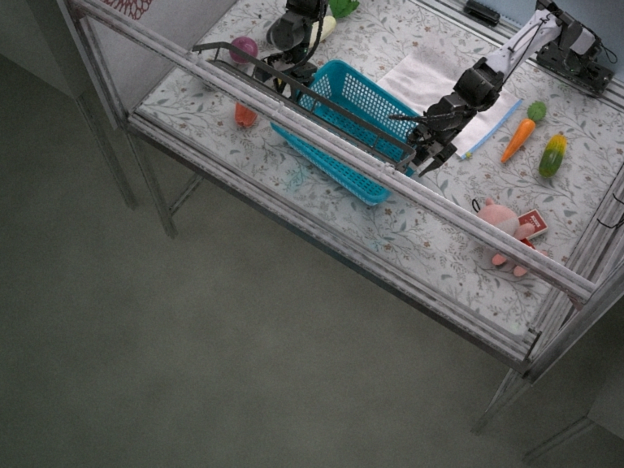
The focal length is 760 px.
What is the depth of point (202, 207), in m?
2.666
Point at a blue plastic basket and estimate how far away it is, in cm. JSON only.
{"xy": [336, 78], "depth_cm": 192.3}
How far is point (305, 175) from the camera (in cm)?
186.9
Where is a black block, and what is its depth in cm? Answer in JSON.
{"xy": [470, 7], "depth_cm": 208.8}
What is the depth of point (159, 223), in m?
2.631
